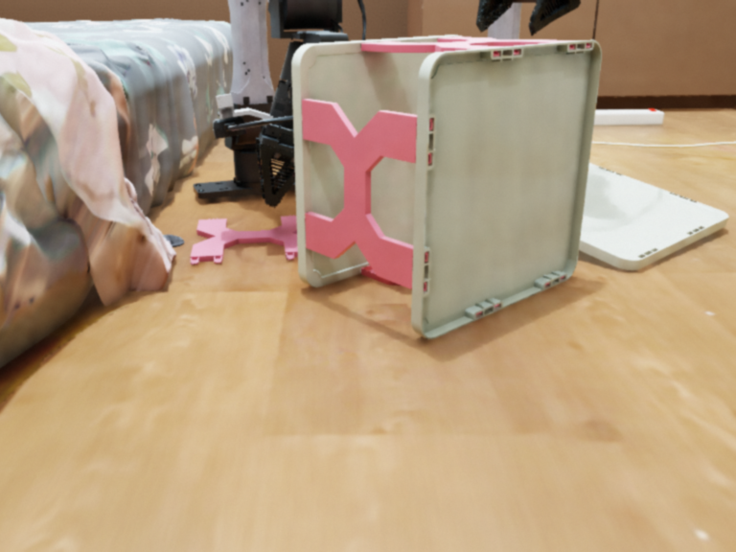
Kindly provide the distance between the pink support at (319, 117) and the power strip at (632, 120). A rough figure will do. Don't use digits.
one hundred thirty-four centimetres
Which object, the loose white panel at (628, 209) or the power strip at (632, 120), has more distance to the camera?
the power strip
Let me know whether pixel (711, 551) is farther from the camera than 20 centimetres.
yep
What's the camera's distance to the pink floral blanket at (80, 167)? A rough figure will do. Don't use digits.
seventy centimetres
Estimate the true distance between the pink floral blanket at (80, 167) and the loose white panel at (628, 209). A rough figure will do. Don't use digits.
seventy-two centimetres
